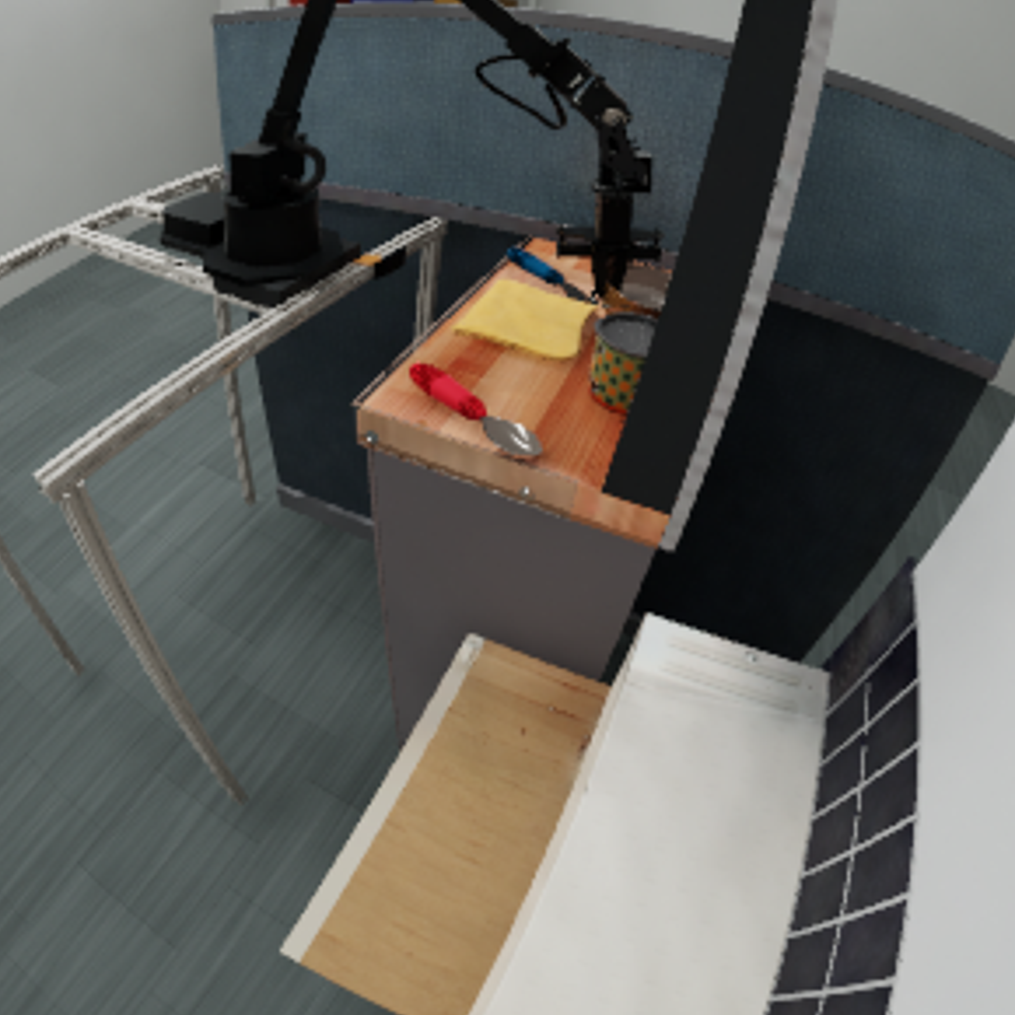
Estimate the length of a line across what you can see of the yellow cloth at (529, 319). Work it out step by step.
True size ≈ 10.8 cm
Opposite edges: (474, 304), (580, 334)
Size in pixels = √((580 − 474)² + (334 − 304)²) = 110 px
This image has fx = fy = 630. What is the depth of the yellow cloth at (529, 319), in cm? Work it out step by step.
Distance = focal length × true size / size in pixels = 630 × 10.8 / 110 = 61.9 cm
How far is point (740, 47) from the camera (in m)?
0.243
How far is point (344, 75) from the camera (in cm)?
74.0
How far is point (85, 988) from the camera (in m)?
0.572
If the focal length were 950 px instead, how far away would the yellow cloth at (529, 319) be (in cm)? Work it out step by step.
Distance = focal length × true size / size in pixels = 950 × 10.8 / 110 = 93.3 cm
